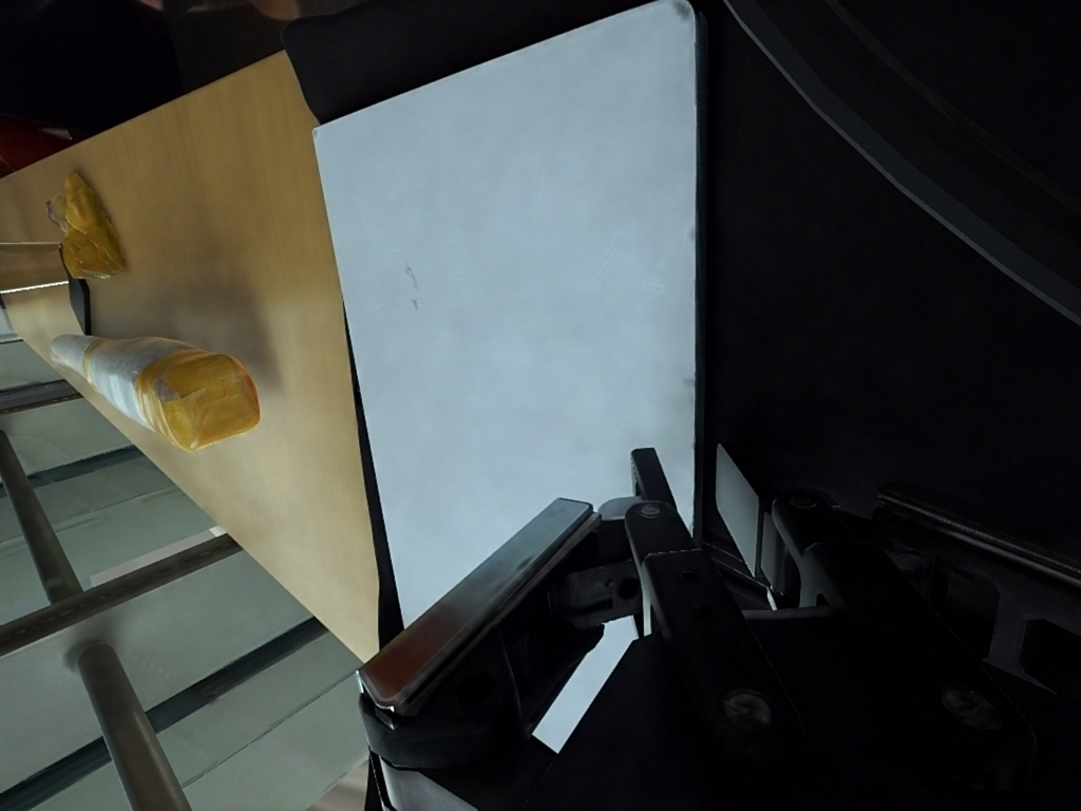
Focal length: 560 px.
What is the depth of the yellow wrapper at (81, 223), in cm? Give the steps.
True size ≈ 13.0 cm
Edge pixels: (66, 180), (101, 278)
Size in pixels = √((101 − 66)² + (278 − 180)²) = 104 px
Depth = focal length × true size ÷ size in pixels = 560 × 13.0 ÷ 104 = 70.0 cm
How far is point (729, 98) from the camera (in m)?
0.139
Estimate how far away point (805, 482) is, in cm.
15.0
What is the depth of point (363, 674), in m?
0.078
